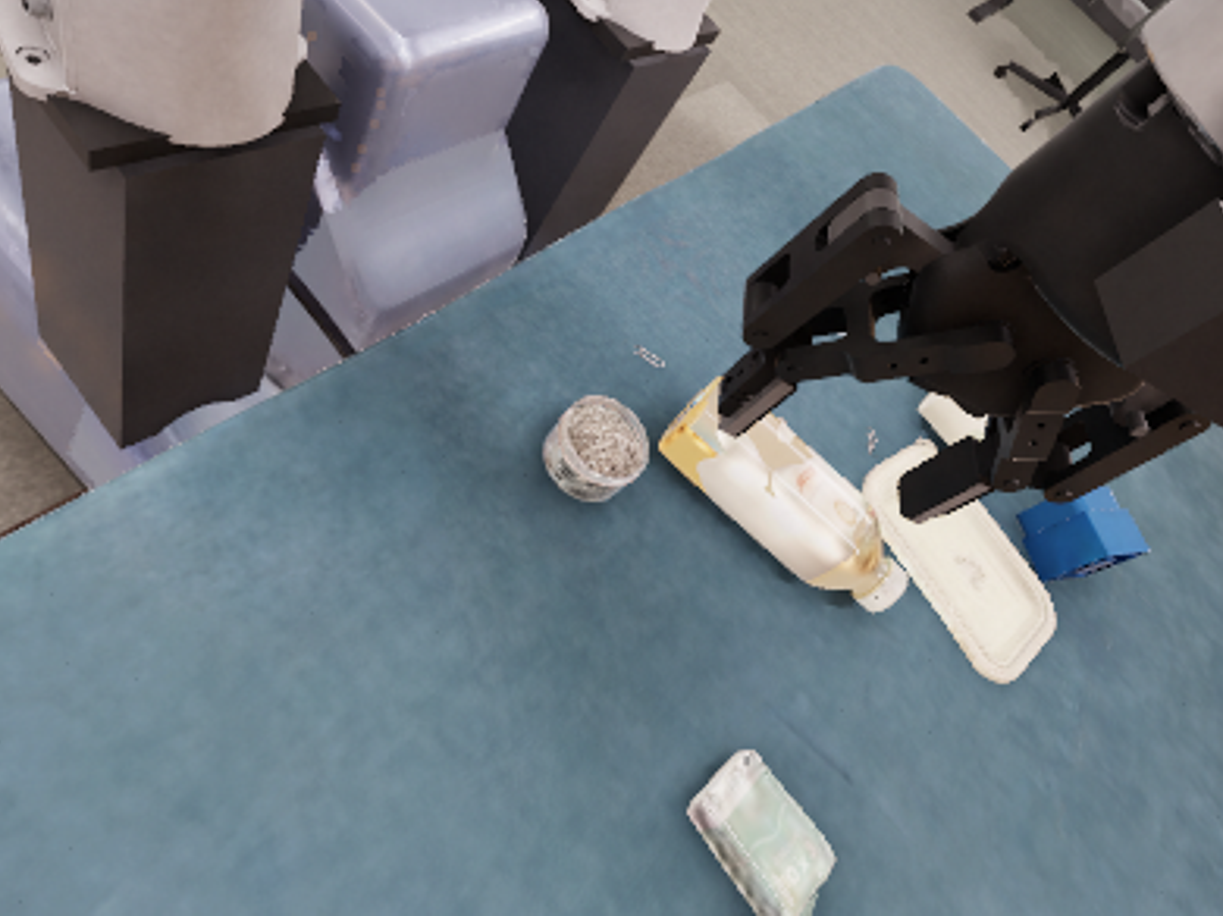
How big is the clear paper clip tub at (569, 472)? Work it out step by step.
Real size ≈ 7.0 cm
Opposite edges: (558, 486), (633, 411)
Size in the image = √((633 - 558)² + (486 - 411)²) = 106 px
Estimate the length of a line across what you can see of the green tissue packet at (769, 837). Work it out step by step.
Real size ≈ 5.4 cm
Opposite edges: (725, 869), (804, 812)
Size in the image = √((804 - 725)² + (869 - 812)²) = 97 px
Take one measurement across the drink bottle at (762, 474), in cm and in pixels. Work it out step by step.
Real size ≈ 17.5 cm
Opposite edges: (688, 405), (881, 583)
Size in the image = √((881 - 688)² + (583 - 405)²) = 263 px
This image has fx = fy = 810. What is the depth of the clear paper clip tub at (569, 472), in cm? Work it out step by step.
Depth = focal length · real size / size in the image = 810 · 7.0 / 106 = 53.5 cm
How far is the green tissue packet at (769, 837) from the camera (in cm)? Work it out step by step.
Depth = focal length · real size / size in the image = 810 · 5.4 / 97 = 45.1 cm
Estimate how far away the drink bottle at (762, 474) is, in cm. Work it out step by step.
Depth = focal length · real size / size in the image = 810 · 17.5 / 263 = 53.9 cm
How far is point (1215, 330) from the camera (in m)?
0.14
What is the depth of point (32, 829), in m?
0.31
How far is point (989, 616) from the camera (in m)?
0.62
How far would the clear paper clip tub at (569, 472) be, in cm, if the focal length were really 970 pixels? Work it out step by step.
Depth = focal length · real size / size in the image = 970 · 7.0 / 106 = 64.1 cm
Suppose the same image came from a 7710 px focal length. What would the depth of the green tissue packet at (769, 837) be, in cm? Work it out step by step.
Depth = focal length · real size / size in the image = 7710 · 5.4 / 97 = 429.2 cm
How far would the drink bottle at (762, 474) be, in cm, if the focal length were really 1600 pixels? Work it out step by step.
Depth = focal length · real size / size in the image = 1600 · 17.5 / 263 = 106.5 cm
